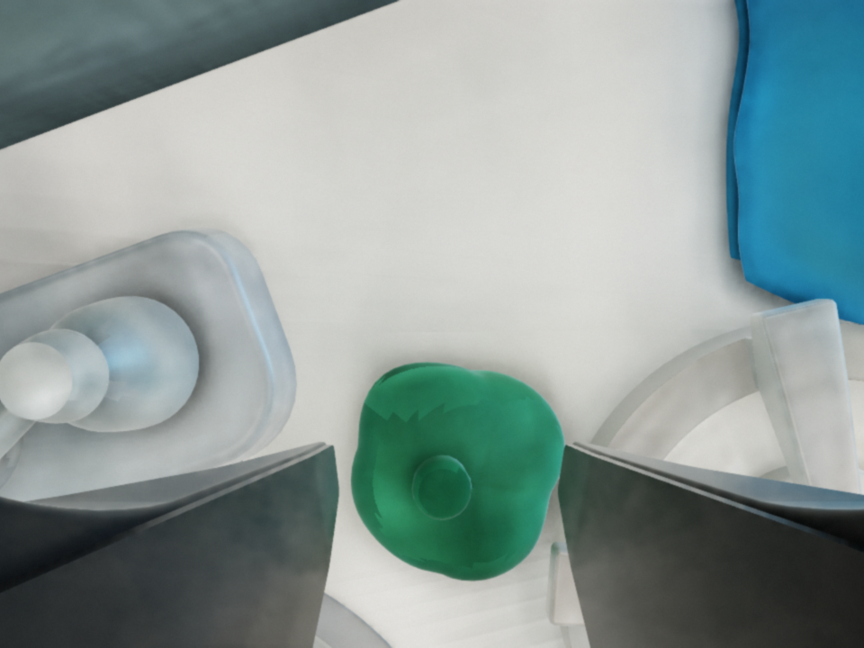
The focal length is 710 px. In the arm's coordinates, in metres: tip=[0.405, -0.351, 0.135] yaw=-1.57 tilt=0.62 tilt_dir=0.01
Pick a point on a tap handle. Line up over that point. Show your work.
Tap handle: at (66, 378)
Spot straight below the gripper: (446, 426)
Error right in the picture ≈ -0.066 m
Error up in the picture ≈ 0.013 m
Picture right, in the arm's axes = (cos(yaw), sin(yaw)) = (cos(-1.57), sin(-1.57)) = (0.001, -1.000)
Picture up, in the arm's axes = (-sin(yaw), cos(yaw)) = (1.000, 0.001)
Move = error right · picture right + error up · picture up = -0.066 · (0.001, -1.000) + 0.013 · (1.000, 0.001) = (0.013, 0.066) m
Goal = tip + move = (0.405, -0.351) + (0.013, 0.066) = (0.418, -0.285) m
Length of the move = √(0.013² + 0.066²) = 0.067 m
Already lined up (within 0.02 m)? 0.067 ≥ 0.02, so no
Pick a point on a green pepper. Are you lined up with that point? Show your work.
Green pepper: at (495, 445)
Spot straight below the gripper: (446, 426)
Error right in the picture ≈ 0.010 m
Error up in the picture ≈ -0.005 m
Picture right, in the arm's axes = (cos(yaw), sin(yaw)) = (cos(-1.57), sin(-1.57)) = (0.001, -1.000)
Picture up, in the arm's axes = (-sin(yaw), cos(yaw)) = (1.000, 0.001)
Move = error right · picture right + error up · picture up = 0.010 · (0.001, -1.000) + (-0.005) · (1.000, 0.001) = (-0.005, -0.010) m
Goal = tip + move = (0.405, -0.351) + (-0.005, -0.010) = (0.400, -0.361) m
Length of the move = √((-0.005)² + (-0.010)²) = 0.011 m
Lined up (within 0.02 m)? 0.011 < 0.02, so yes
